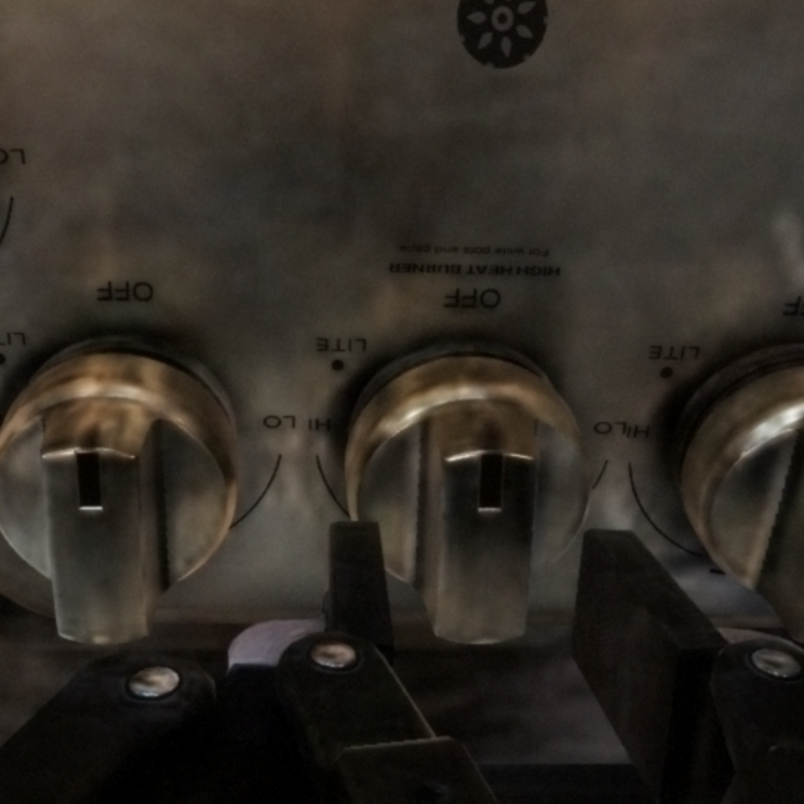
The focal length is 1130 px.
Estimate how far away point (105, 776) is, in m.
0.101
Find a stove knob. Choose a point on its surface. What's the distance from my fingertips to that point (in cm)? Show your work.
Where the fingertips would meet: pixel (477, 579), depth ~ 17.0 cm
Stove knob: pixel (511, 476), depth ~ 17.4 cm
Ahead = object depth - fingertip depth = 17.4 - 17.0 = 0.4 cm
Right of the fingertips ~ 0.6 cm
Down from the fingertips ~ -1.5 cm
Total distance = sqrt(ahead**2 + right**2 + down**2) = sqrt(0.4**2 + 0.6**2 + (-1.5)**2) = 1.7 cm
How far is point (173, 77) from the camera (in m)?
0.185
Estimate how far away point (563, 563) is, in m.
0.229
